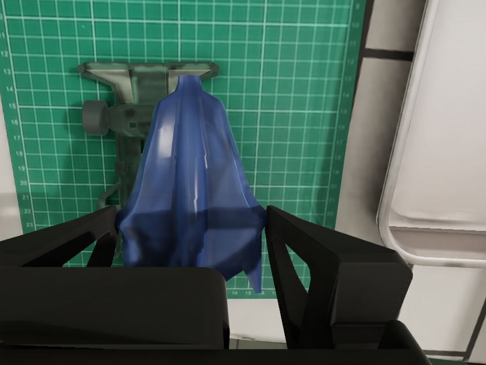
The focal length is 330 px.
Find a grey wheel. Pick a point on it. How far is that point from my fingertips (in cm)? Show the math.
Where the fingertips would meet: pixel (191, 216), depth ≈ 16.3 cm
Grey wheel: pixel (96, 121), depth ≈ 18.9 cm
Forward = object depth - fingertip depth = 18.9 - 16.3 = 2.6 cm
Right of the fingertips ≈ -5.6 cm
Down from the fingertips ≈ -5.2 cm
Distance = sqrt(forward^2 + right^2 + down^2) = sqrt(2.6^2 + (-5.6)^2 + (-5.2)^2) = 8.1 cm
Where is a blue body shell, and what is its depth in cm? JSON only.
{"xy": [161, 216], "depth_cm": 15.7}
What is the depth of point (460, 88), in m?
0.208
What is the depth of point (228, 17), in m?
0.194
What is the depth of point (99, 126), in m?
0.191
